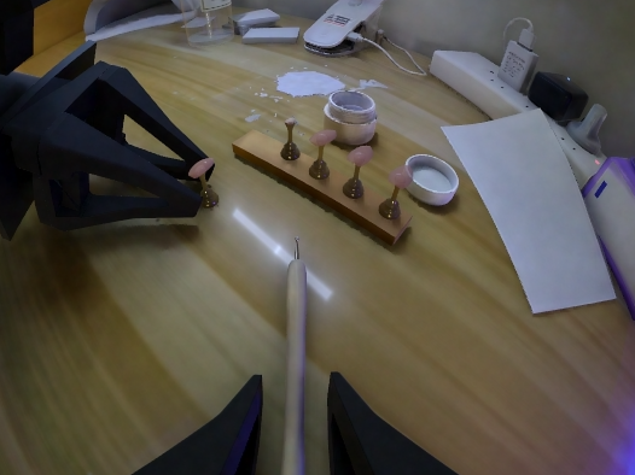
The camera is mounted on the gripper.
Prompt: In the direction the gripper is pointing, how far off is the white desk lamp located at column 333, row 23 (centimeters)? No need to be exact.
Response: 26 centimetres

Prompt: Could you tell me how far to the left or right the white desk lamp located at column 333, row 23 is from the fingers (centimeters)? No need to be exact.
Response: right: 4 centimetres

Prompt: End effector frame, image vertical: up or down toward the white desk lamp located at column 333, row 23?
Response: up

Prompt: sideways + vertical offset from gripper axis to the black adapter
Use centimeters. No need to be exact.
Response: right: 22 centimetres, then up: 15 centimetres

Prompt: In which lateral direction, left or right, does the white jar lid sit relative to the gripper?
Response: right

